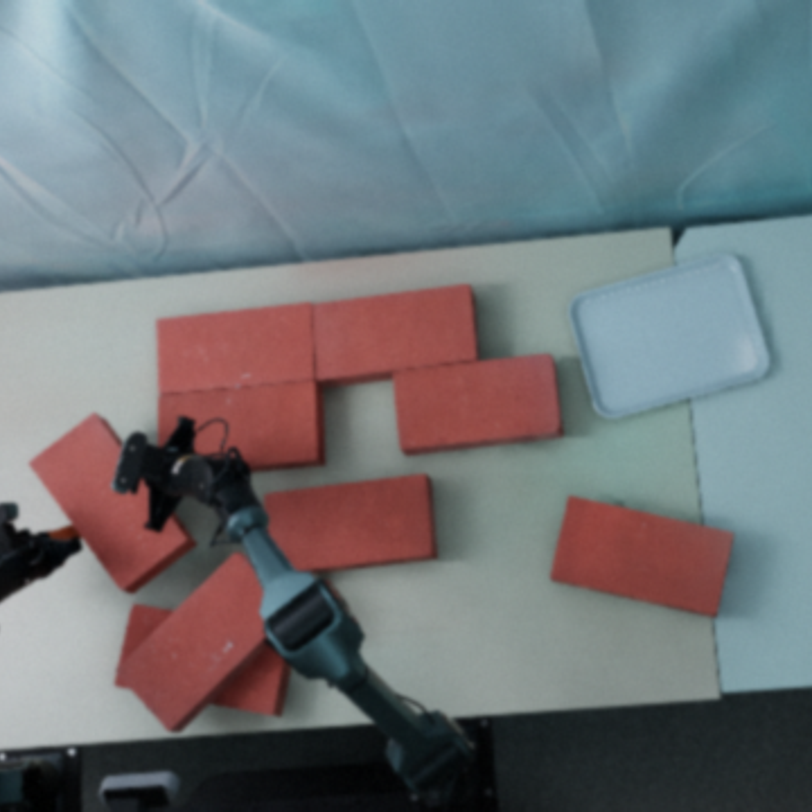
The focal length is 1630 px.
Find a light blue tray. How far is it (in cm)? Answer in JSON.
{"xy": [662, 350], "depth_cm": 238.0}
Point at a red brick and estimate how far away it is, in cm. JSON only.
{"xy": [366, 334], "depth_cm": 239.2}
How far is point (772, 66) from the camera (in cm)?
198.6
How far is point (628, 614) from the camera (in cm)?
230.4
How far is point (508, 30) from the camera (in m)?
1.844
